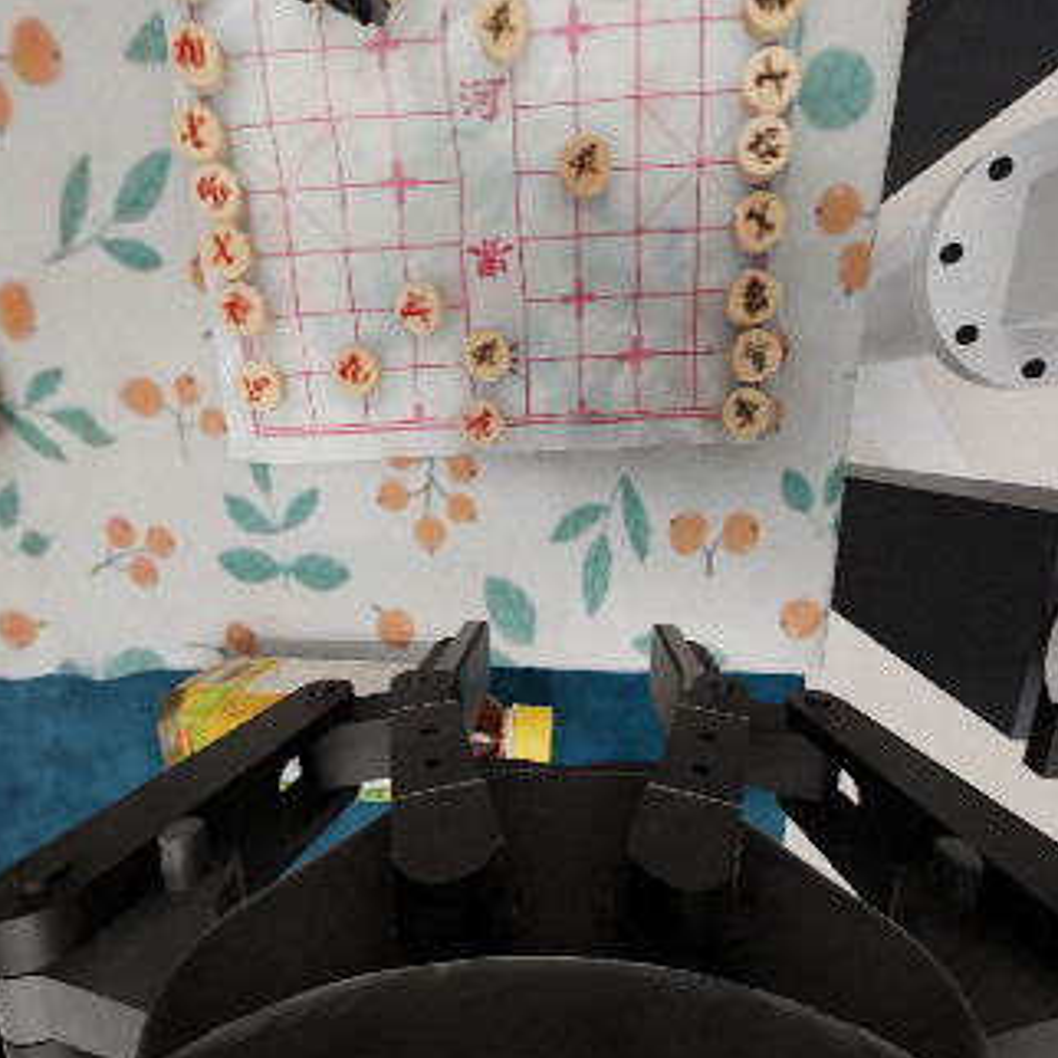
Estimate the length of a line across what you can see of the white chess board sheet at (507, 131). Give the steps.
Physical size: about 25.1 cm
Edge pixels: (234, 144), (748, 121)
Size in the image = sqrt((748 - 234)^2 + (144 - 121)^2) = 515 px
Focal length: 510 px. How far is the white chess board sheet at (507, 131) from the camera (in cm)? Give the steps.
Distance from the camera = focal length * physical size / size in the image = 510 * 25.1 / 515 = 24.9 cm
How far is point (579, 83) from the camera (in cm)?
23.9
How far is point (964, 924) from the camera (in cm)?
6.4
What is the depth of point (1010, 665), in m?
0.311
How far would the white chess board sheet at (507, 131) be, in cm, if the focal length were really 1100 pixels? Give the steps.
Distance from the camera = focal length * physical size / size in the image = 1100 * 25.1 / 515 = 53.6 cm
